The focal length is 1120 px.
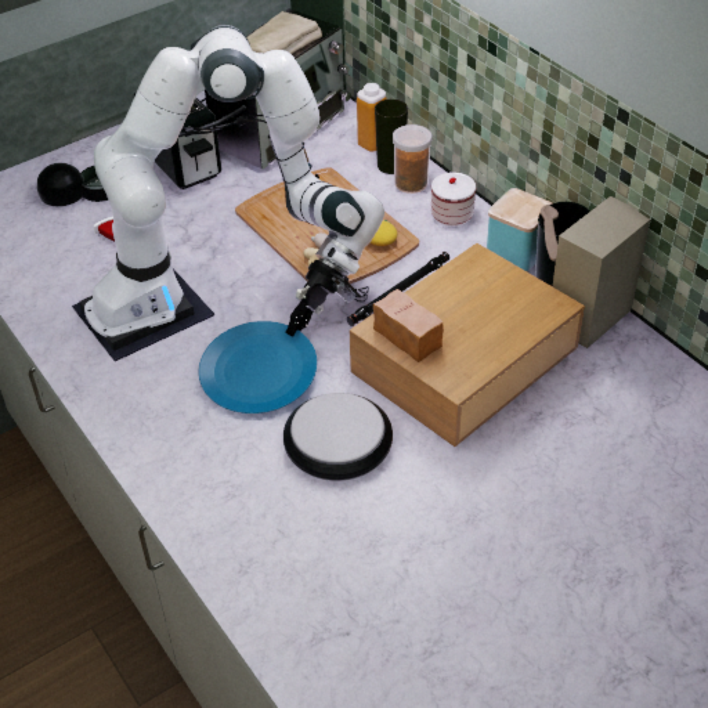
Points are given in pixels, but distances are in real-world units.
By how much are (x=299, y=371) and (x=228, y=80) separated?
2.082 feet

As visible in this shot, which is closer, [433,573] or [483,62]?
[433,573]

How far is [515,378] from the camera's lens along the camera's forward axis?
2.31 m

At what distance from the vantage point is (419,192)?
288.6 centimetres

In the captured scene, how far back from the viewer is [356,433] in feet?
7.36

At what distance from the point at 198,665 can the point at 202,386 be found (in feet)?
2.14

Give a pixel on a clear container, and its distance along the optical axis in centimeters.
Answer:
(412,162), 281.1 centimeters

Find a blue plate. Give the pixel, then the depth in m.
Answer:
[273, 369], 2.421 m

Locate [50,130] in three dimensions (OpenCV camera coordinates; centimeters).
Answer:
(-81.7, -60.1, 301.0)

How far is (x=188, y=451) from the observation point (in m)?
2.28

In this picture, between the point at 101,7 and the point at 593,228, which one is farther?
the point at 101,7

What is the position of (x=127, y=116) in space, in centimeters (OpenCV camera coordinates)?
(-45.5, -47.7, 225.1)

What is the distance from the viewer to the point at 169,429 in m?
2.33

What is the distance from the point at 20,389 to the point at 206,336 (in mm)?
784

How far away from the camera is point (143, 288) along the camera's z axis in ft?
8.08

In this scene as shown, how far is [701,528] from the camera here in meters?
2.12

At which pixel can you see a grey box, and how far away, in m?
(604, 245), 2.313 m

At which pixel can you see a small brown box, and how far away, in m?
(404, 332), 2.253 m

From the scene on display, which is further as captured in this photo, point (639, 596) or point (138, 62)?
point (138, 62)

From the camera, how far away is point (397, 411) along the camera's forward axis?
234.8 centimetres

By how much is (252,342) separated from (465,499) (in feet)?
2.02

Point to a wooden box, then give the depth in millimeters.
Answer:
(483, 336), 2320 millimeters
